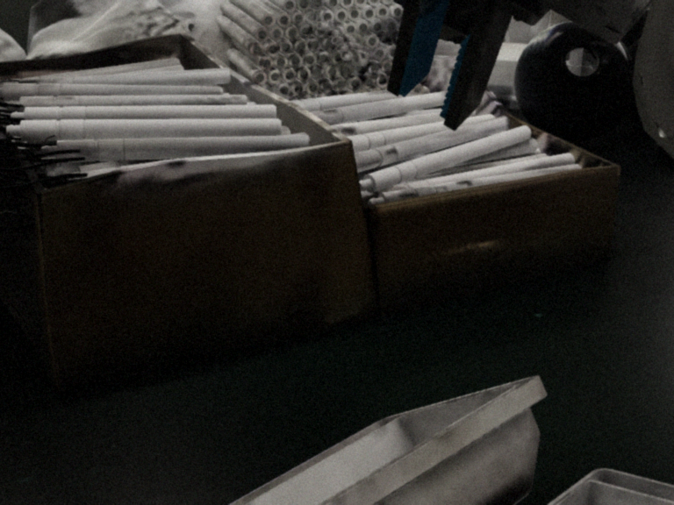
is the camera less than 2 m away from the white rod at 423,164 Yes
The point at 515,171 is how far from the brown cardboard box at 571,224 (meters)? 0.05 m
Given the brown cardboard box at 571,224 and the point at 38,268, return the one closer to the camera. The point at 38,268
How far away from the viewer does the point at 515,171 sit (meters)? 0.80 m
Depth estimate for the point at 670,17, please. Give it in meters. 0.22 m
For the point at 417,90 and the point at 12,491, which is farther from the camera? The point at 417,90
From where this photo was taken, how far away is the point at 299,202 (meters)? 0.70 m
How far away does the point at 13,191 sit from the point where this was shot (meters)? 0.68 m
